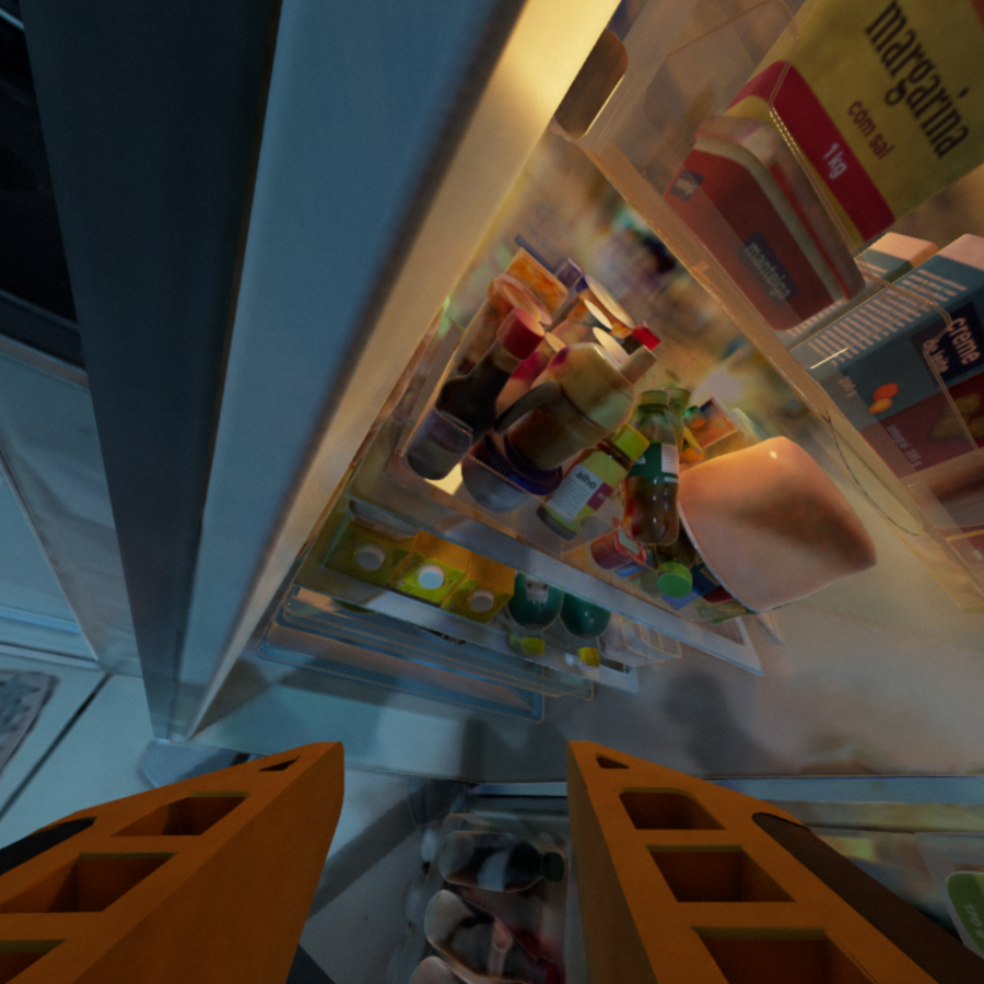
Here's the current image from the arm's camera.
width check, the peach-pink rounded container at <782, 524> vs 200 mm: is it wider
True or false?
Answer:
false
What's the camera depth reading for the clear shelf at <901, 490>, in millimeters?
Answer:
242 mm
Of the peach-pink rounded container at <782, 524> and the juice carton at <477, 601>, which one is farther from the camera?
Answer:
the juice carton
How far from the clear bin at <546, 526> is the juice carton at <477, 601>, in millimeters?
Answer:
191 mm
